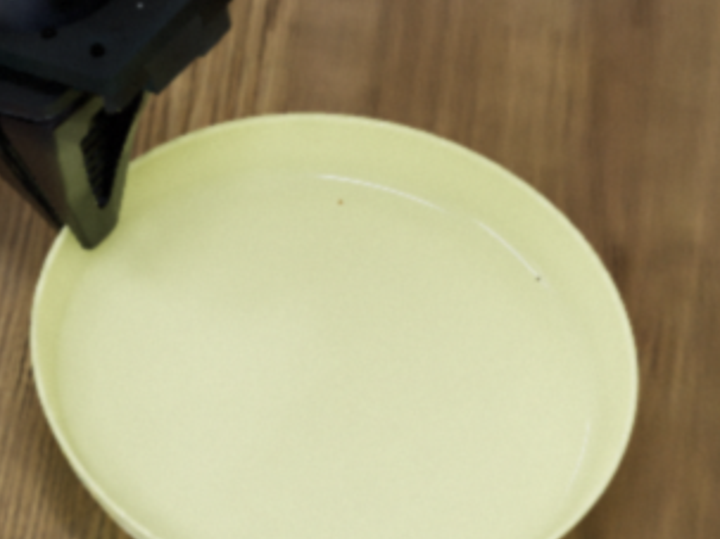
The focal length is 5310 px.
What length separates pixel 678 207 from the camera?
5.612ft

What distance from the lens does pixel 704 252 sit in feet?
5.581

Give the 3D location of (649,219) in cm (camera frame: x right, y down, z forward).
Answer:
(9.3, -1.6, 170.7)

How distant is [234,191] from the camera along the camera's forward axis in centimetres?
165.0

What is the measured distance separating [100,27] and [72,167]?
5.4cm

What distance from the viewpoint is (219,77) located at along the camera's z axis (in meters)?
1.725

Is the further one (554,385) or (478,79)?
(478,79)

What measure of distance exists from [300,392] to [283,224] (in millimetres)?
65

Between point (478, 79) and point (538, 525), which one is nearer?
point (538, 525)

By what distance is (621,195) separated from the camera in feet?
5.615

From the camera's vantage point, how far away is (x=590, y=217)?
5.594ft

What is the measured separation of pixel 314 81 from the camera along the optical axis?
1727 mm

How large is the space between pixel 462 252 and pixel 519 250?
0.018 m

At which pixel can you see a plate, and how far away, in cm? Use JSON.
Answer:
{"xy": [438, 388], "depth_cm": 161.3}

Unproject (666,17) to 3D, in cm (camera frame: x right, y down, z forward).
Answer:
(10.1, -8.3, 175.6)

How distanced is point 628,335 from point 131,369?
151 mm

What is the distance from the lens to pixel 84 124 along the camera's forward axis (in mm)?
1558
